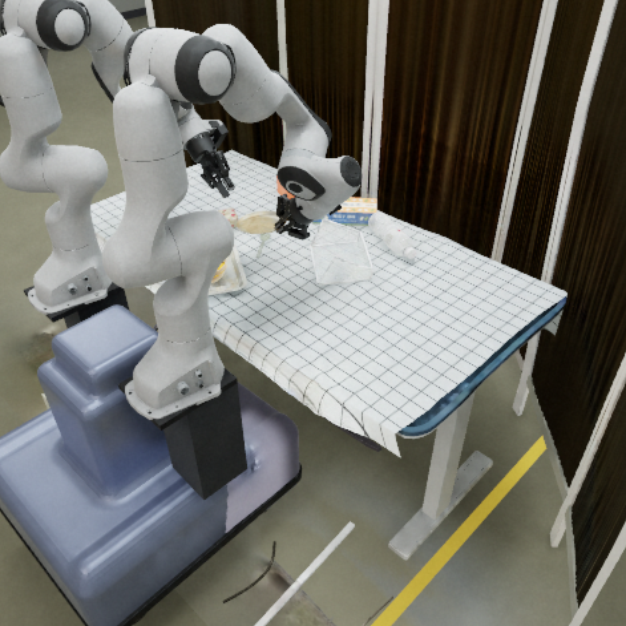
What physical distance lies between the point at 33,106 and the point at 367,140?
1.175 metres

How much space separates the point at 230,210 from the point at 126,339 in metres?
0.641

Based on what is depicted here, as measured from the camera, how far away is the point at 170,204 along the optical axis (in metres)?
1.068

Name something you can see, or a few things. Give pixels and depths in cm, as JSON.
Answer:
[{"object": "clear plastic bottle", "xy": [375, 223], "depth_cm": 182.1}, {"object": "white wire mesh basket", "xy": [336, 266], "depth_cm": 162.3}]

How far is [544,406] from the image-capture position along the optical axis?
77.24 inches

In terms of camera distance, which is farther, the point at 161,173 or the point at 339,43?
the point at 339,43

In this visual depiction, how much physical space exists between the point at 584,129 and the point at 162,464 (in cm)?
138.6

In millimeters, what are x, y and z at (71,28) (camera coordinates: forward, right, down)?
(1238, -490, -575)

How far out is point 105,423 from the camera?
1405mm

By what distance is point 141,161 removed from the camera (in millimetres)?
1017

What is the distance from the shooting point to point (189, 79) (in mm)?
957

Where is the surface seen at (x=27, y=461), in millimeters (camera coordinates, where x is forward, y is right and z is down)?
(1629, -777, 405)

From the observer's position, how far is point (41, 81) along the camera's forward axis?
4.244 feet

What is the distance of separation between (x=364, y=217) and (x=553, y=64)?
708 mm

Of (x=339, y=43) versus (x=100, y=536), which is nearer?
(x=100, y=536)

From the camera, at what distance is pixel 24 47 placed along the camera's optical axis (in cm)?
125.0

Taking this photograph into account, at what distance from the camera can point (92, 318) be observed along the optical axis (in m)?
1.503

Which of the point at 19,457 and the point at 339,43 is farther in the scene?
the point at 339,43
